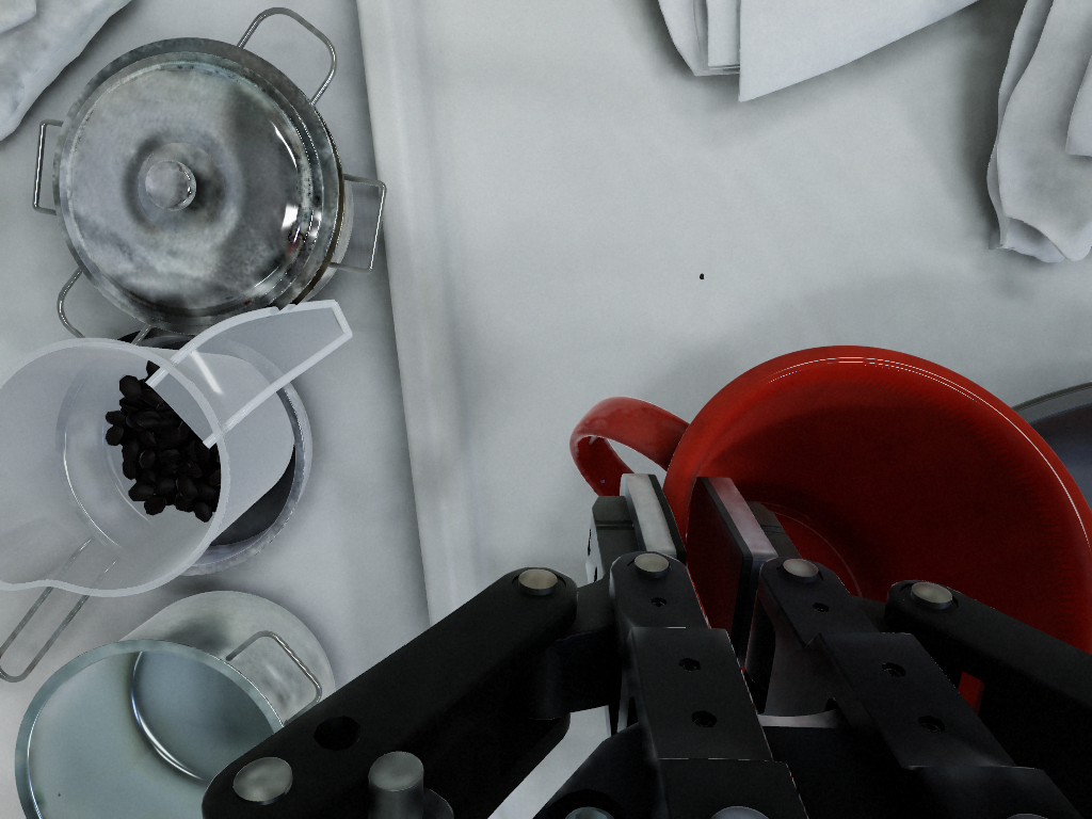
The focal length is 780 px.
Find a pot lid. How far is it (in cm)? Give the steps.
Pixel: (204, 182)
Edges: (67, 230), (314, 145)
Apparent span = √((314 - 67)² + (230 - 145)²) = 261 px
Physical span ≈ 9.2 cm
Distance = focal length · physical span / apparent span = 780 · 9.2 / 261 = 27.5 cm
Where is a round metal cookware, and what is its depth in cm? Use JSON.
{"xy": [190, 46], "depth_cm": 26.8}
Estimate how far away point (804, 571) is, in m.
0.121
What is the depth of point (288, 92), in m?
0.268
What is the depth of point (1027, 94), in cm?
26.6
